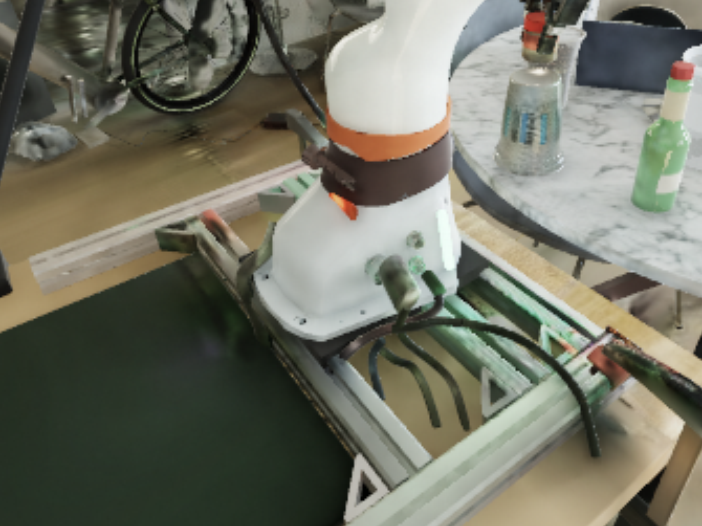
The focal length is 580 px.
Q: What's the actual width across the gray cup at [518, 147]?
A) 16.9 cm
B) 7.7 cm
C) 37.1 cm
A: B)
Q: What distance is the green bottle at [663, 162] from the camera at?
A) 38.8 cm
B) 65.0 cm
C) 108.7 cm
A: B)
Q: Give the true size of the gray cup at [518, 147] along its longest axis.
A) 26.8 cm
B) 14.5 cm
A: B)
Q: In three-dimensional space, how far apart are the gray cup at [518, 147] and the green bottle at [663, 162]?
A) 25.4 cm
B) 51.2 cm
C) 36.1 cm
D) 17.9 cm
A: D)
